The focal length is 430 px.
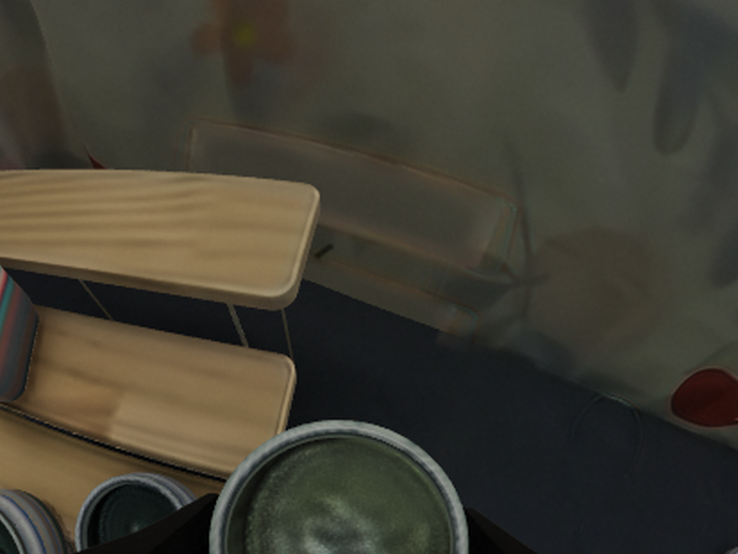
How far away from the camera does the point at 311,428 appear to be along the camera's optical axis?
0.092 meters

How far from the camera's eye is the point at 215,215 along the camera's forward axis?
0.158 m

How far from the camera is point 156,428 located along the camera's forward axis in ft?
0.506

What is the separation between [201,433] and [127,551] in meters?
0.105

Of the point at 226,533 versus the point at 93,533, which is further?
the point at 93,533

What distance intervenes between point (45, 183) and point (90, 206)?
4.2 cm

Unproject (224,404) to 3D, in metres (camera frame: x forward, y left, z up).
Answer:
(0.163, 0.059, -0.051)

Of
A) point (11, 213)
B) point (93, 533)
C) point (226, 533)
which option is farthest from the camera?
point (11, 213)

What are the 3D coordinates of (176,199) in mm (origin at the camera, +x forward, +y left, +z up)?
(163, 78, 33)

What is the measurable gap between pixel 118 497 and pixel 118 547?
121 millimetres

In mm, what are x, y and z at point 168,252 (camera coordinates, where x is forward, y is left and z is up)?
(147, 73, 10)

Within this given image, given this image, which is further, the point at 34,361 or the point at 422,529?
the point at 34,361

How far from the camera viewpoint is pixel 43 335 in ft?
0.560

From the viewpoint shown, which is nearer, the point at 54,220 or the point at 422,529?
the point at 422,529

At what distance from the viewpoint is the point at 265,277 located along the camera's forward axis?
143 millimetres

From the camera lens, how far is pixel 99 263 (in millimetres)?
142

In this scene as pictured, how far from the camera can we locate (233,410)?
162 millimetres

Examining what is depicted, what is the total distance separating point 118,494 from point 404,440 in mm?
141

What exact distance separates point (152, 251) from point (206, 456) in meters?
0.083

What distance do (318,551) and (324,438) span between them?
27 mm

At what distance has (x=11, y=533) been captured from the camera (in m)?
0.120

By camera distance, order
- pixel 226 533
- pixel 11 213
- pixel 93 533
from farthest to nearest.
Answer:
pixel 11 213 → pixel 93 533 → pixel 226 533

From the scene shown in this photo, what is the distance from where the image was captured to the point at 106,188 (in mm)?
165
